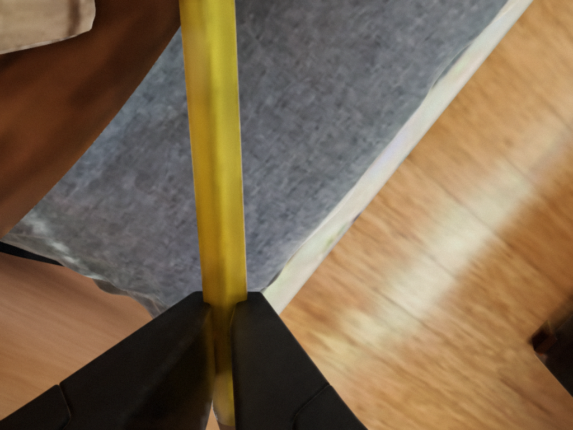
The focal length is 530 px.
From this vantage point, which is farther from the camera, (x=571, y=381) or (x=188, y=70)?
(x=571, y=381)

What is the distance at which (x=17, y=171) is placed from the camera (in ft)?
0.327

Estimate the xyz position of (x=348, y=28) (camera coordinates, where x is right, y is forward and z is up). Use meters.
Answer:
(0.066, 0.564, 0.200)

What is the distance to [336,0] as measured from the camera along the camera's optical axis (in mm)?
553

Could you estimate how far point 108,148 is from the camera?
557 millimetres

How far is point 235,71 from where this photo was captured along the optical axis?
7.2 cm

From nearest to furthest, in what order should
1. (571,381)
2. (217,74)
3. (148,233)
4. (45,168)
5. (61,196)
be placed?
(217,74) < (45,168) < (61,196) < (148,233) < (571,381)

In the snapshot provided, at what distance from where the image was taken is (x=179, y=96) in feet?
1.843

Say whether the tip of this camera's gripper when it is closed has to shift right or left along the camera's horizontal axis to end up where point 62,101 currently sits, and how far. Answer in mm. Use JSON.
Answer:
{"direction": "left", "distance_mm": 31}

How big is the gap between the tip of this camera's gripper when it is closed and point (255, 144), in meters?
0.500

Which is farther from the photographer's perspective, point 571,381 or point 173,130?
point 571,381

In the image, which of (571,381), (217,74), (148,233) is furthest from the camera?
(571,381)

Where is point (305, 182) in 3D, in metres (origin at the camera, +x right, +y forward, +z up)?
(0.022, 0.615, 0.038)

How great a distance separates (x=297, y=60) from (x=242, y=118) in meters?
0.088

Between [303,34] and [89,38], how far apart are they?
50.2 cm

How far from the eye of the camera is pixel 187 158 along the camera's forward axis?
580 millimetres

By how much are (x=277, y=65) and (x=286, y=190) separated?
140 millimetres

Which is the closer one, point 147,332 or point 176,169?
point 147,332

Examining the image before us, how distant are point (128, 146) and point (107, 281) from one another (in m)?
0.287

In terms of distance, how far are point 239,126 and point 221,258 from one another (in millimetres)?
20

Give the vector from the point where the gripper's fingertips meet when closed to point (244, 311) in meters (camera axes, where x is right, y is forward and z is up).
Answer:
(0.003, -0.013, 0.002)

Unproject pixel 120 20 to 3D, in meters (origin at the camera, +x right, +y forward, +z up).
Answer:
(-0.029, 0.093, 0.034)

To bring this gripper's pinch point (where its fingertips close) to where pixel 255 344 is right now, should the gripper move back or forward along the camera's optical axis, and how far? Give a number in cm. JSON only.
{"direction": "back", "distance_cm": 2.6}

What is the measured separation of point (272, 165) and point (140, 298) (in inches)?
12.09

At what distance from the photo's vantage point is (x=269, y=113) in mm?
578

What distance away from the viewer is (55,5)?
62 mm

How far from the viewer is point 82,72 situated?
3.75 inches
